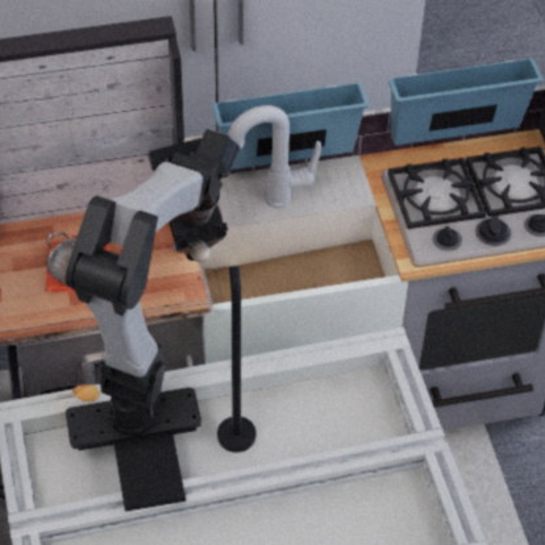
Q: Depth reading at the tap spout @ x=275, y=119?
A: About 2.27 meters.
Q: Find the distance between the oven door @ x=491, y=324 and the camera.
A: About 2.52 meters.
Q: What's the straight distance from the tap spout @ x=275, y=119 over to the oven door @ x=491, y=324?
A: About 0.57 meters.
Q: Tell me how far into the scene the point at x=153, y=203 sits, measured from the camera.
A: About 1.86 meters.
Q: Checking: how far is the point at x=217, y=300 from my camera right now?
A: About 2.43 meters.
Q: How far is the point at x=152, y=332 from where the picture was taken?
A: About 2.31 meters.
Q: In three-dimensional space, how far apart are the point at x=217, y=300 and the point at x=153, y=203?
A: About 0.59 meters.
